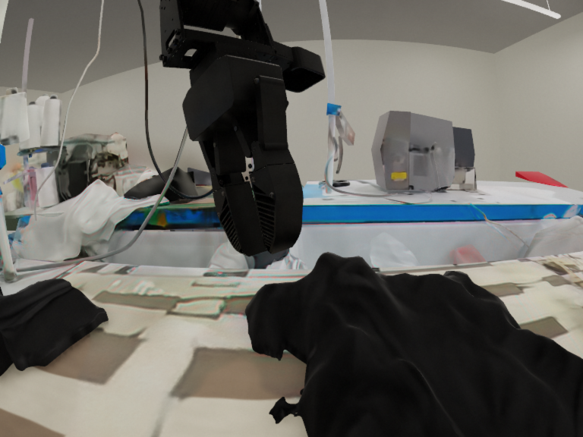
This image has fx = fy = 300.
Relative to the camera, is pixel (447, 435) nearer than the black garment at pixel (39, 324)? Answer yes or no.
Yes
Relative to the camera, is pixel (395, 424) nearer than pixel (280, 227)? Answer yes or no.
Yes
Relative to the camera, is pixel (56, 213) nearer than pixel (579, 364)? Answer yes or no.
No
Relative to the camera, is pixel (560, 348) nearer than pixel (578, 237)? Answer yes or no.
Yes
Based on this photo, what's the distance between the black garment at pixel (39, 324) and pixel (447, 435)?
265 millimetres
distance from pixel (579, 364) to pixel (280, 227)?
202 millimetres
